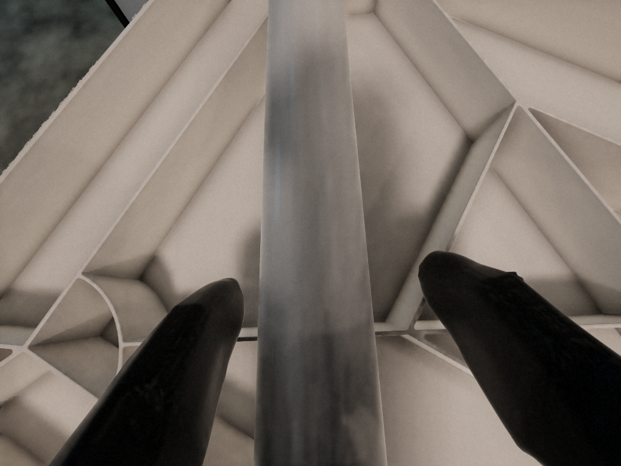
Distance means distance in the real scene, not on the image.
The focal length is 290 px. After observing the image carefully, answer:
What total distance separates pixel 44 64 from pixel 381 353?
1.570 m

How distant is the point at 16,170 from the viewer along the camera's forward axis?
4.97 inches

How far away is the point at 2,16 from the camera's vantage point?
1156mm

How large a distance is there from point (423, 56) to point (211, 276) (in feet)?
0.538

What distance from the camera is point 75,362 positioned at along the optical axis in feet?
0.374

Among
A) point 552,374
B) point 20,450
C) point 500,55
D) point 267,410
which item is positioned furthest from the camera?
point 500,55

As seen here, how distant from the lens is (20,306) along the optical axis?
0.146 m

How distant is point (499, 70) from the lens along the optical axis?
169mm

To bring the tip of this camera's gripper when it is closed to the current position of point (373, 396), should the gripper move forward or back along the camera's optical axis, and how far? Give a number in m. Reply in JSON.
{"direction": "back", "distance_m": 0.032}

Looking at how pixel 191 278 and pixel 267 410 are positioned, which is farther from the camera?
pixel 191 278

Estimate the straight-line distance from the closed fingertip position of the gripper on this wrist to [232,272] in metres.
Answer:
0.062

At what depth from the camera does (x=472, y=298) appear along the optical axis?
0.075 meters

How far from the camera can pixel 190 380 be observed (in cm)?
6.0

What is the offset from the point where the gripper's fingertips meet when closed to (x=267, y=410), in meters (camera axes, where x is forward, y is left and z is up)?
(-0.033, 0.018, -0.027)

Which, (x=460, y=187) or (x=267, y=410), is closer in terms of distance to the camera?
(x=267, y=410)

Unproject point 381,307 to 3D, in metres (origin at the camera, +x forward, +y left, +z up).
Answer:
(0.141, -0.034, -0.036)

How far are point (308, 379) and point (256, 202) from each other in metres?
0.103

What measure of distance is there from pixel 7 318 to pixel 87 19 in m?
1.508

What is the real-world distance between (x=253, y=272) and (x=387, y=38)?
0.522 ft

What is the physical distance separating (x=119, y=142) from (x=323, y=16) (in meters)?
0.131

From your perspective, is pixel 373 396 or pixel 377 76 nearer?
pixel 373 396

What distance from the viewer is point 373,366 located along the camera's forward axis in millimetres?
78

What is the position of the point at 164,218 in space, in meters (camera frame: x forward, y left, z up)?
(0.144, 0.072, 0.007)

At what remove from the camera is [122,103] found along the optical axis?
15.5 cm

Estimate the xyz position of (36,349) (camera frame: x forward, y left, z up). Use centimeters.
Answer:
(10.9, 10.2, -4.3)

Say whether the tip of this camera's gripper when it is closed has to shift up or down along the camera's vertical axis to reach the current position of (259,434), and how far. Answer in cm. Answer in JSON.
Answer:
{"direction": "down", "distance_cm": 3.4}

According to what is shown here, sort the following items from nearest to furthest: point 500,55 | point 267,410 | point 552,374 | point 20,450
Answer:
point 552,374 < point 267,410 < point 20,450 < point 500,55
